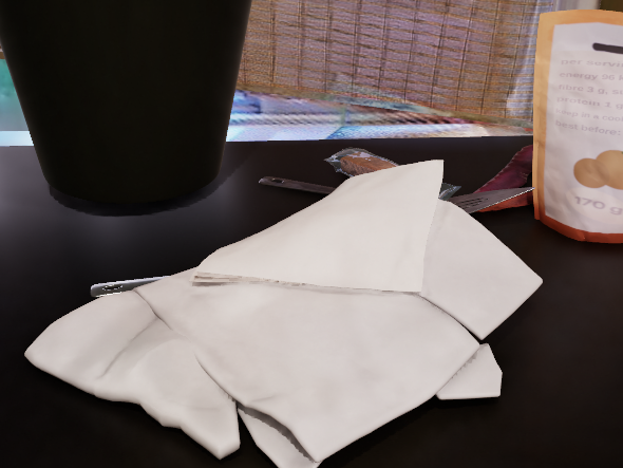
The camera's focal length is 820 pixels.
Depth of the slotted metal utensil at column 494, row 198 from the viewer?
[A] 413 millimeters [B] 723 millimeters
B
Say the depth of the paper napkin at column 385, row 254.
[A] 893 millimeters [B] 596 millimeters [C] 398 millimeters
B
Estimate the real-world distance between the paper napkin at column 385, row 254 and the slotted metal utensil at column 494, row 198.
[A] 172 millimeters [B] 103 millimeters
A
